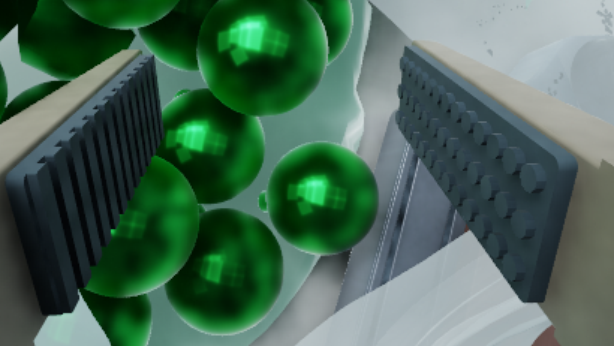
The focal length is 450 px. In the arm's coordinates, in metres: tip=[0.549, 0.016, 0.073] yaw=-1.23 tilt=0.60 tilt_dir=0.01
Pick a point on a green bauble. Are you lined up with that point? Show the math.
Green bauble: at (250, 68)
Going straight down, the gripper lands at: (260, 106)
Offset right in the image ≈ -0.004 m
Offset up in the image ≈ 0.008 m
Image right, in the arm's axes = (cos(yaw), sin(yaw)) = (cos(-1.23), sin(-1.23)) = (0.334, -0.942)
Image up, in the arm's axes = (-sin(yaw), cos(yaw)) = (0.942, 0.334)
Move = offset right × image right + offset up × image up = -0.004 × (0.334, -0.942) + 0.008 × (0.942, 0.334) = (0.006, 0.006) m
Target = tip + move = (0.549, 0.016) + (0.006, 0.006) = (0.555, 0.022) m
Distance to move = √(0.006² + 0.006²) = 0.008 m
Lined up (within 0.02 m)? 0.008 < 0.02, so yes
